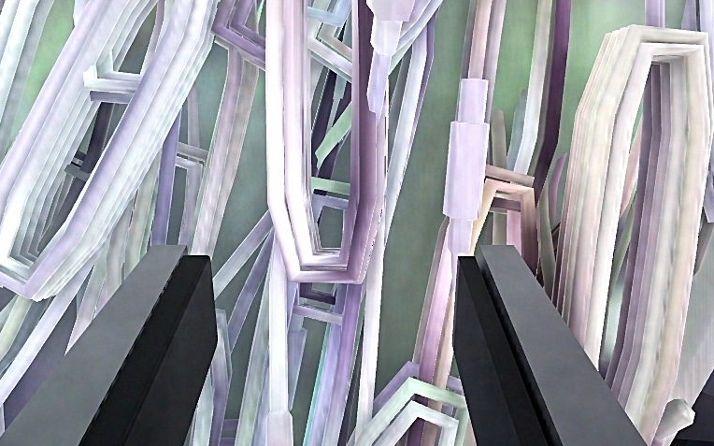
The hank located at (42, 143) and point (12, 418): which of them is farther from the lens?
point (12, 418)
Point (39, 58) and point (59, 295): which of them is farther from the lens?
point (39, 58)
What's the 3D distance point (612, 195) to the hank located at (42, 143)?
10.1 cm
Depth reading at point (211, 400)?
12.8 cm
